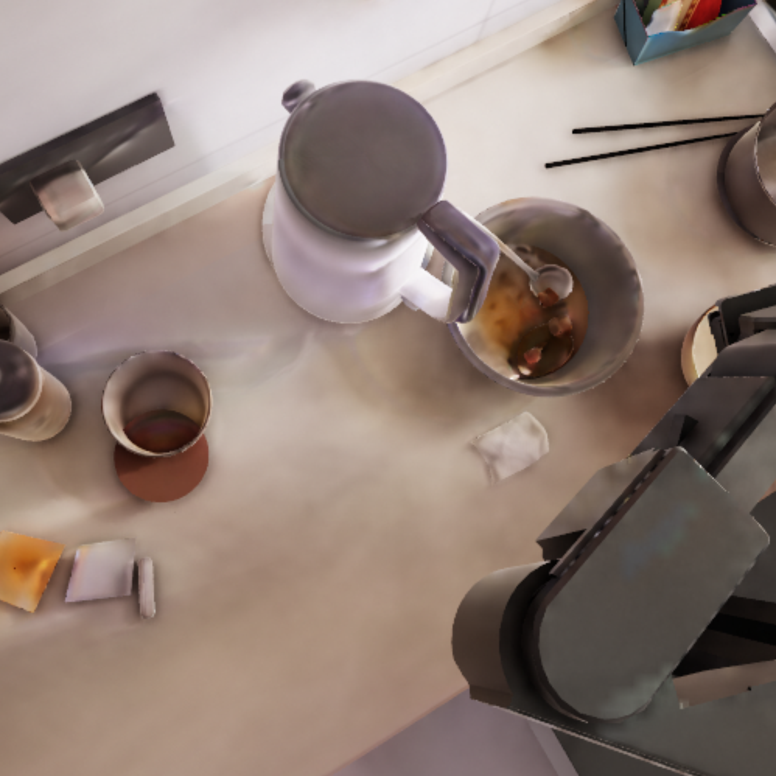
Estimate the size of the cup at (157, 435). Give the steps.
True size ≈ 15.4 cm
Endpoints: (157, 350), (157, 502)
Size in pixels = 502 − 350 = 152 px
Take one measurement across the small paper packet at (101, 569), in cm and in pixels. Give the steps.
True size ≈ 5.9 cm
Endpoints: (71, 573), (133, 566)
Size in pixels = √((133 − 71)² + (573 − 566)²) = 62 px
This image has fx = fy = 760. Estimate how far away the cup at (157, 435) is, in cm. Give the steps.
Depth = focal length × true size / size in pixels = 760 × 15.4 / 152 = 77.0 cm
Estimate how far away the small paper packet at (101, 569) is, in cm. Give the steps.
Depth = focal length × true size / size in pixels = 760 × 5.9 / 62 = 72.3 cm
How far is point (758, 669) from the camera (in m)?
0.50
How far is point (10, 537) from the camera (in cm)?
76.7
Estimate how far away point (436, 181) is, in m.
0.60
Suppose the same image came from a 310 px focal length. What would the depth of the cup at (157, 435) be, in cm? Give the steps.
Depth = focal length × true size / size in pixels = 310 × 15.4 / 152 = 31.4 cm
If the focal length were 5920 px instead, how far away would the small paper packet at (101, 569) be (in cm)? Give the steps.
Depth = focal length × true size / size in pixels = 5920 × 5.9 / 62 = 563.4 cm
